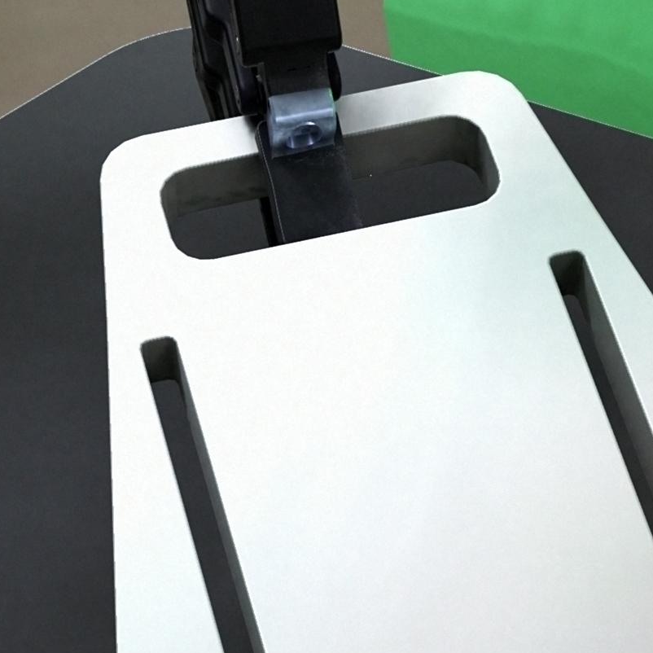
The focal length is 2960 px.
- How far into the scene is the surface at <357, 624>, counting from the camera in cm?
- 70.2 centimetres
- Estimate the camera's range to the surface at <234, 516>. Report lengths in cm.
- 71.8 centimetres
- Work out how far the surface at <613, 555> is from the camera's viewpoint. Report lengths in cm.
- 71.3 centimetres
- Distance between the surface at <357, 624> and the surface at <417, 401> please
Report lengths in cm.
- 6.5 centimetres
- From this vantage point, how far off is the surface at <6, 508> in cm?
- 87.3 centimetres
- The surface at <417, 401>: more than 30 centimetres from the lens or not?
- yes
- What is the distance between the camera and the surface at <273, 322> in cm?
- 75.1 centimetres
